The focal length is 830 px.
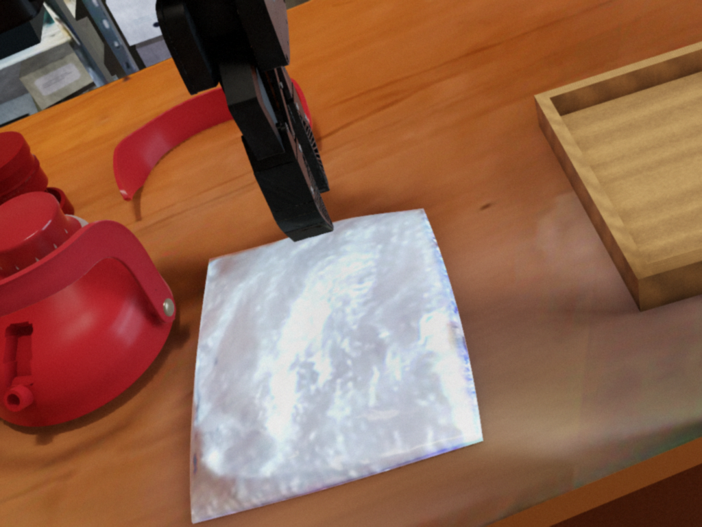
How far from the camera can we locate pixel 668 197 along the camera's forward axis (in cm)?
47.4

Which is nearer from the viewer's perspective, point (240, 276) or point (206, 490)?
point (206, 490)

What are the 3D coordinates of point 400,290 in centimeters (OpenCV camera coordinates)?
(2.8, 1.5, 47.7)

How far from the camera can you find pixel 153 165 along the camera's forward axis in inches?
26.38

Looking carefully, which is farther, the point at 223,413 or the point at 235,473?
the point at 223,413

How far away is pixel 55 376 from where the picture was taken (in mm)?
471

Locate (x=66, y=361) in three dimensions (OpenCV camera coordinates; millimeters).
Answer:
(-161, 56, 471)

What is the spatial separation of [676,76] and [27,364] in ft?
1.45

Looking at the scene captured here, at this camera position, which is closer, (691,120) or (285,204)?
(285,204)

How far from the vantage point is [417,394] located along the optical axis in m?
0.42

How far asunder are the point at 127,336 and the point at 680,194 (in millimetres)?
327

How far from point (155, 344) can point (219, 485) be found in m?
0.11

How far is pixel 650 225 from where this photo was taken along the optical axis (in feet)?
1.52

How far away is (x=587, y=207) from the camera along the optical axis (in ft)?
1.60

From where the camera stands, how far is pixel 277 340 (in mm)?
478

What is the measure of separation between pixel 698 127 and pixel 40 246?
397mm

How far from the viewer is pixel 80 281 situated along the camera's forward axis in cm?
48.6
